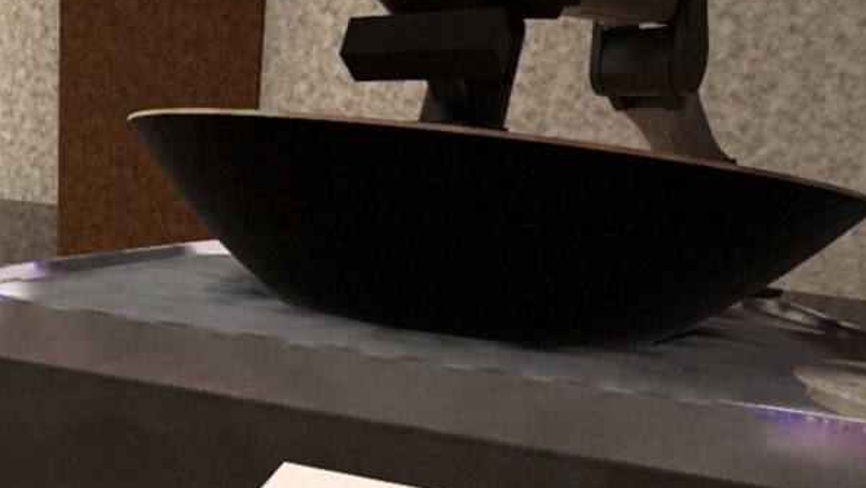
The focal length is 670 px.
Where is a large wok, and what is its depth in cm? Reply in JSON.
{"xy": [558, 281], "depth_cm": 34.6}
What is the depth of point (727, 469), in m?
0.264
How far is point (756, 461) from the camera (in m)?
0.261
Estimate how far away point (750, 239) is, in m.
0.335
